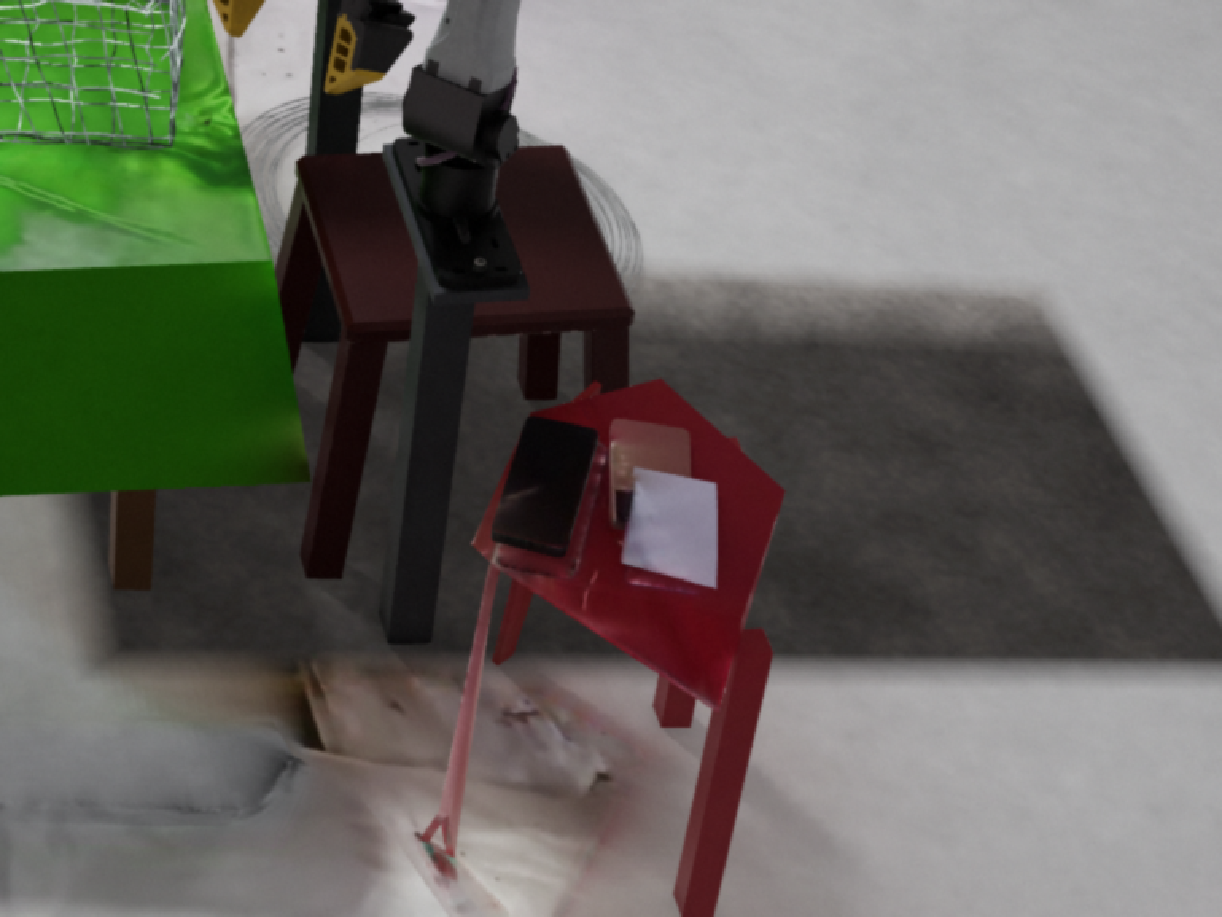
The real width of the white paper located at (x=678, y=524) is roughly seven centimetres.
The red stool located at (x=638, y=610) sits two hundred fifty-one centimetres from the camera.
The 3D distance between the pinkish-beige phone located at (x=634, y=452) and the black smartphone located at (x=549, y=459) comes to seven centimetres.
